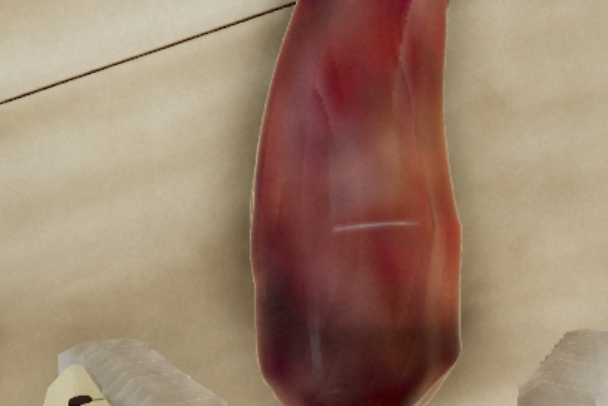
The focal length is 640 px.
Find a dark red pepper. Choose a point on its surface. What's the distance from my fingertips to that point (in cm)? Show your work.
Where the fingertips would meet: at (353, 361), depth ≈ 14.3 cm
Dark red pepper: at (373, 220), depth ≈ 12.9 cm
Ahead = object depth - fingertip depth = 12.9 - 14.3 = -1.4 cm
Right of the fingertips ≈ 0.4 cm
Down from the fingertips ≈ -3.2 cm
Straight-line distance = √(ahead² + right² + down²) = √((-1.4)² + 0.4² + (-3.2)²) = 3.5 cm
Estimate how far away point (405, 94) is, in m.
0.133
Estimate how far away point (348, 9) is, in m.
0.129
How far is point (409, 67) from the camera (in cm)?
13.3
